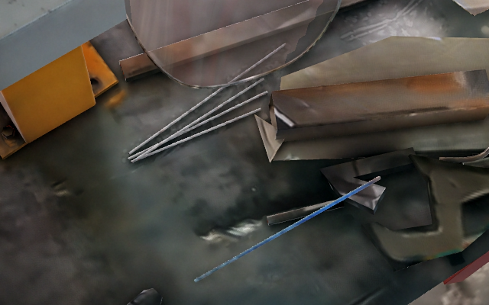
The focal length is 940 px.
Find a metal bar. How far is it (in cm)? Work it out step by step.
Location: (136, 64)
Edges: (122, 72), (151, 62)
Apparent size = √((151 − 122)² + (72 − 62)²) = 31 px
True size ≈ 4.0 cm
Distance from the camera = focal length × true size ÷ apparent size = 940 × 4.0 ÷ 31 = 121.3 cm
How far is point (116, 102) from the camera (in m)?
1.198
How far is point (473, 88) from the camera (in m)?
1.179
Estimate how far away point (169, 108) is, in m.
1.199
